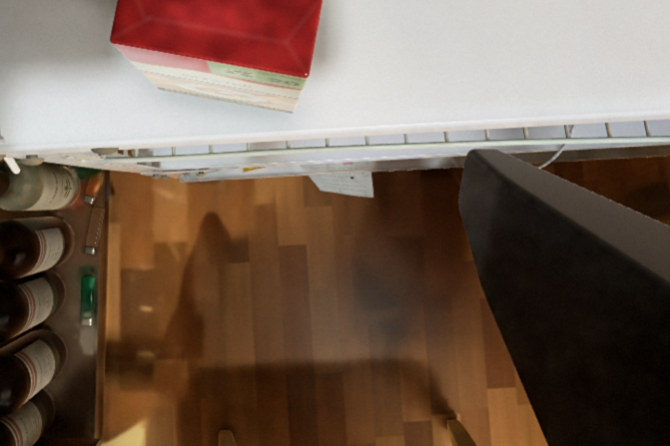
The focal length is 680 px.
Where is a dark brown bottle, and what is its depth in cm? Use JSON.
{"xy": [45, 349], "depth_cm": 100.8}
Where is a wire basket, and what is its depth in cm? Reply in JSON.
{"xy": [569, 139], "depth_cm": 42.4}
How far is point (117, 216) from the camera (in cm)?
116.8
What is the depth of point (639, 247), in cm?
6.8
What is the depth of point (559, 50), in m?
0.268
